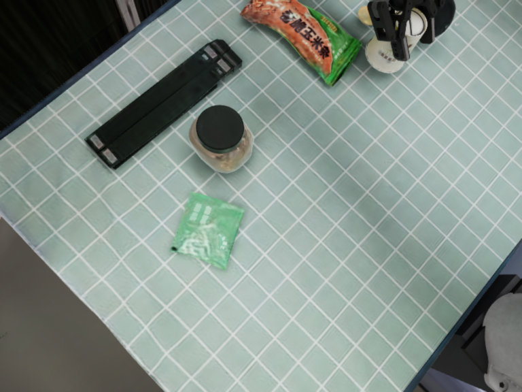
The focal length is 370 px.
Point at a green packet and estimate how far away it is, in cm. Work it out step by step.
Pixel: (213, 223)
Endpoints: (198, 258), (218, 199)
Size in pixels = √((218 − 198)² + (258 − 199)²) = 62 px
Real size ≈ 9.3 cm
Distance from the camera = focal length × real size / size in pixels = 370 × 9.3 / 62 = 55.5 cm
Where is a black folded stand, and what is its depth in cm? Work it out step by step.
Pixel: (174, 86)
Endpoints: (98, 155), (230, 48)
Size in pixels = √((230 − 98)² + (155 − 48)²) = 170 px
Real size ≈ 26.9 cm
Distance from the camera = focal length × real size / size in pixels = 370 × 26.9 / 170 = 58.5 cm
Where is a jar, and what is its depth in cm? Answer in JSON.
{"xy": [225, 165], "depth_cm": 54.5}
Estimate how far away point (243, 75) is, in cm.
62.4
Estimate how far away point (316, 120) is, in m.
0.621
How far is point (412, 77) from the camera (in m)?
0.659
